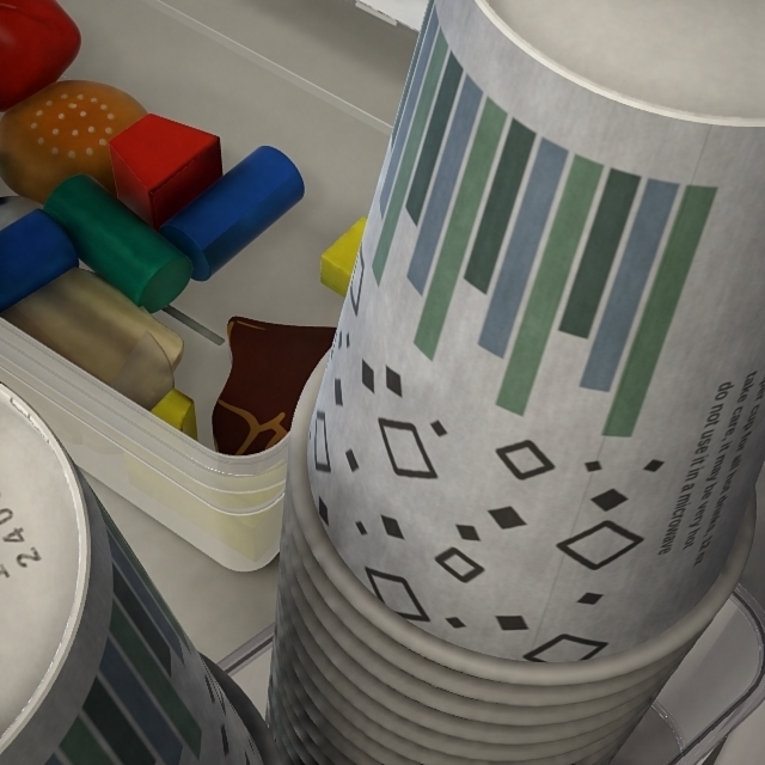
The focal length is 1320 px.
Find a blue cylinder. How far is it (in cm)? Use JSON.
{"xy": [215, 227], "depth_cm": 53.5}
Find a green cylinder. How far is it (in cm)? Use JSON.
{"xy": [121, 238], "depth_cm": 52.7}
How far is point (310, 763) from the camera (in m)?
0.31
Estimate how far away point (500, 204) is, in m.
0.16
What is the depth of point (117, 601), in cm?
14.3
